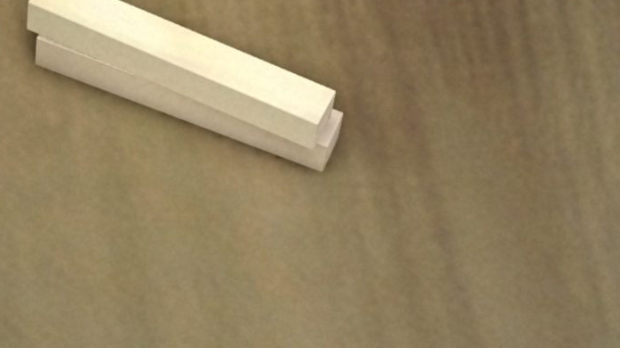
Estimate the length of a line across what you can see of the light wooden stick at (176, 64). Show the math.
Real size ≈ 1.4 cm
Edge pixels: (167, 88), (191, 30)
Size in the image = sqrt((191 - 167)^2 + (88 - 30)^2) = 63 px
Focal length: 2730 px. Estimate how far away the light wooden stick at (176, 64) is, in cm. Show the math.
Distance from the camera = focal length * real size / size in the image = 2730 * 1.4 / 63 = 60.7 cm
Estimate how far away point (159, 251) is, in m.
0.58
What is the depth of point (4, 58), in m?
0.61
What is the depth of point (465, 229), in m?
0.59
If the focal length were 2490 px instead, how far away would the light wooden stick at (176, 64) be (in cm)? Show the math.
Distance from the camera = focal length * real size / size in the image = 2490 * 1.4 / 63 = 55.3 cm
